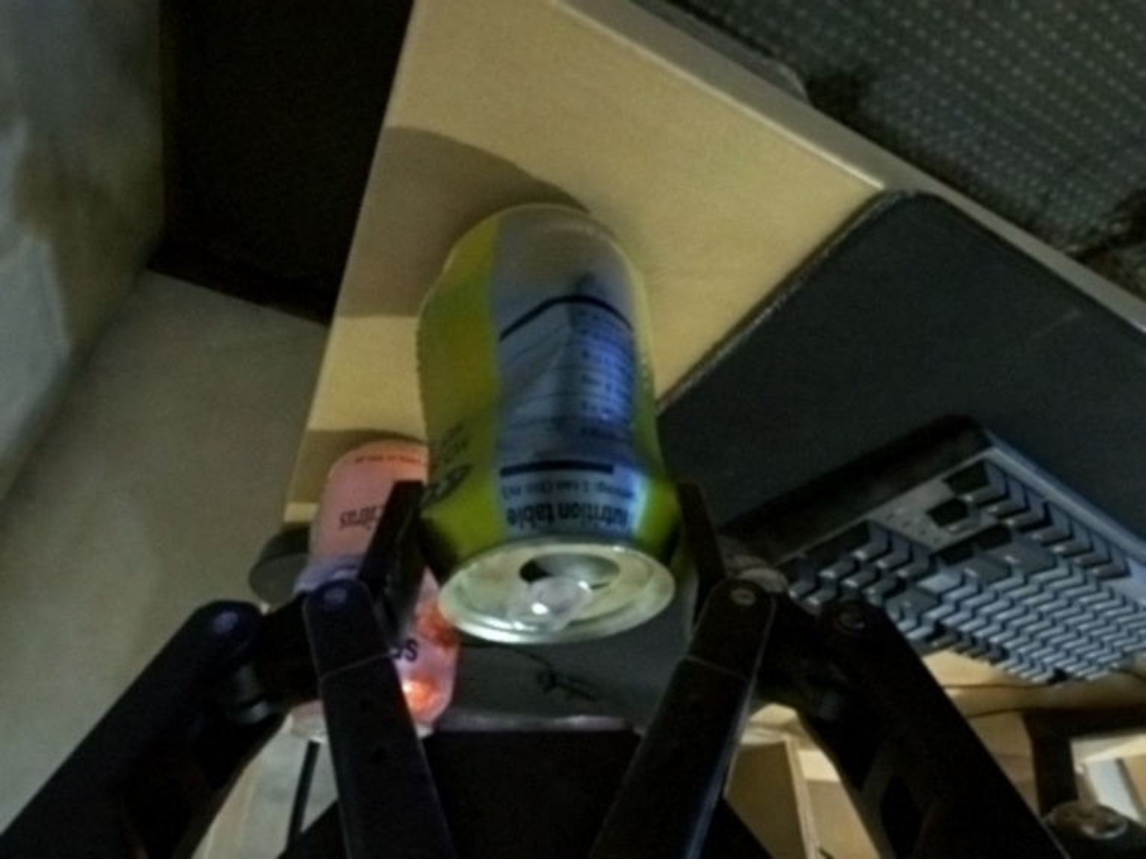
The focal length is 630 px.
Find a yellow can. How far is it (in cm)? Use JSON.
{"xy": [536, 381], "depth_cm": 13.8}
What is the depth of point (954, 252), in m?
0.206
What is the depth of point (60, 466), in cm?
82.0
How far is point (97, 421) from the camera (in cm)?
87.0
